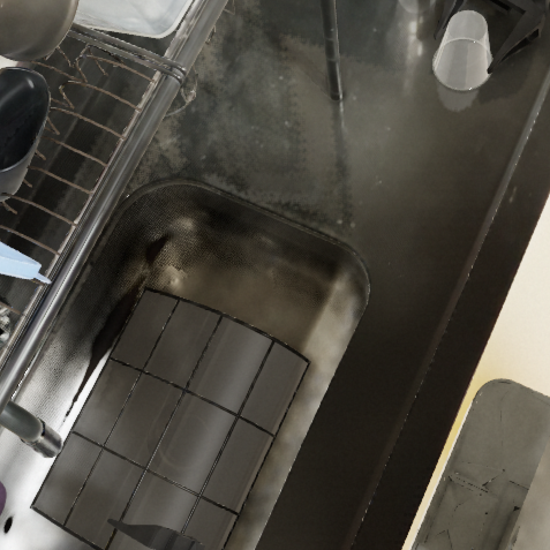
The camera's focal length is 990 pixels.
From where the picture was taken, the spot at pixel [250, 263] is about 1.27m away.
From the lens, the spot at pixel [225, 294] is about 1.26m away.
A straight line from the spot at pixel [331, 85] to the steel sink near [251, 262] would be 0.26m long.
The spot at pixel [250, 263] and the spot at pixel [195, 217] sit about 0.09m from each other.
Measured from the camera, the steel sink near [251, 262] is 1.27m away.
